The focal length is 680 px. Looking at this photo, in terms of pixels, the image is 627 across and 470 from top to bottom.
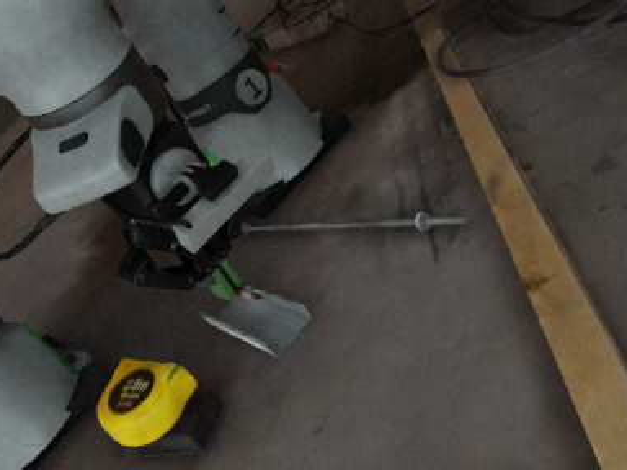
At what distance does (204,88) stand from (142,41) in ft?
0.27

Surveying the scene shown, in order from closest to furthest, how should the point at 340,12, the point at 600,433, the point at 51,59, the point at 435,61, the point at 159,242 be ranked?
the point at 600,433 → the point at 51,59 → the point at 159,242 → the point at 435,61 → the point at 340,12

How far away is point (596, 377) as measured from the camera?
1.195 feet

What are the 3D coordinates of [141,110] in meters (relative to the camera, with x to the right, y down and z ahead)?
(-0.112, -0.081, 0.433)

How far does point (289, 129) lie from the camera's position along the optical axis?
79.4cm

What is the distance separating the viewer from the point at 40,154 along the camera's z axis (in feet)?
1.38

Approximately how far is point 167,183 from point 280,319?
0.672 ft

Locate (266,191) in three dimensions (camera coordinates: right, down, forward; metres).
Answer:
(-0.055, -0.051, 0.791)

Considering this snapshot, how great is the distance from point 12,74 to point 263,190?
422 millimetres

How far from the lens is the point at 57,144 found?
41.7 centimetres

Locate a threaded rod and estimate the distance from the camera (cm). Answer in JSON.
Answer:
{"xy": [425, 219], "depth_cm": 57.9}

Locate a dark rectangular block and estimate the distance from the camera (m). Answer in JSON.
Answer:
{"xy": [195, 431], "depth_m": 0.521}

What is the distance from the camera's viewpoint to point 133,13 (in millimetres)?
690

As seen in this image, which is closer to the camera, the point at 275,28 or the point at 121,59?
the point at 121,59

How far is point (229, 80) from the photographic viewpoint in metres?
0.75

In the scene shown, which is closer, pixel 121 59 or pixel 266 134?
pixel 121 59

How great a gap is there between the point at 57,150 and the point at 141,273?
0.12 metres

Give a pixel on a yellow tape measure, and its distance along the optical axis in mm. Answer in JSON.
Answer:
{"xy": [126, 407], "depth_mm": 517}

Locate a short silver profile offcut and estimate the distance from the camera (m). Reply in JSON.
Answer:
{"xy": [268, 314], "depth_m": 0.622}

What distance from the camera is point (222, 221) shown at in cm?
43.0

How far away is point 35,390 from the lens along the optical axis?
2.124 feet

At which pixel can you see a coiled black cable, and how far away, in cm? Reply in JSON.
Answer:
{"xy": [551, 22], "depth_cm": 72.6}
